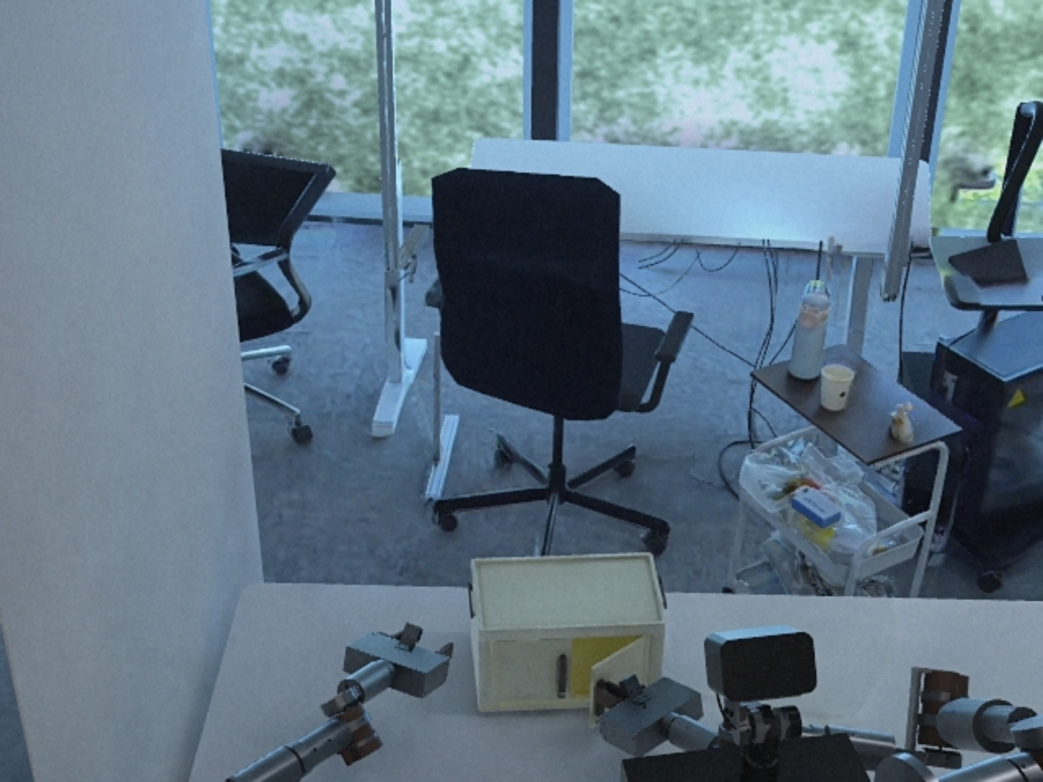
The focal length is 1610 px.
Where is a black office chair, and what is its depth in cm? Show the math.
Position in the image: (523, 331)
Endpoints: (441, 358), (667, 373)
Span in pixels = sqrt((667 - 441)^2 + (373 - 358)^2) = 226 px
True span ≈ 57.7 cm
Distance from the camera = focal length * true span / span in pixels = 1610 * 57.7 / 226 = 411.0 cm
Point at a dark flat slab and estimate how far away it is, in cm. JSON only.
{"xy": [994, 267], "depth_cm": 370.4}
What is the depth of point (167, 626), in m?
2.554
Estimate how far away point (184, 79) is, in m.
2.665
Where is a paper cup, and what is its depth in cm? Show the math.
Position in the image: (835, 395)
Endpoints: (838, 361), (838, 410)
Span in pixels = 410 - 361 = 49 px
True span ≈ 11.4 cm
Distance from the camera = focal length * true span / span in pixels = 1610 * 11.4 / 49 = 374.6 cm
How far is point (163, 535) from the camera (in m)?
2.526
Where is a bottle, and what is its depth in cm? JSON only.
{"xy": [807, 316], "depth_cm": 378.7}
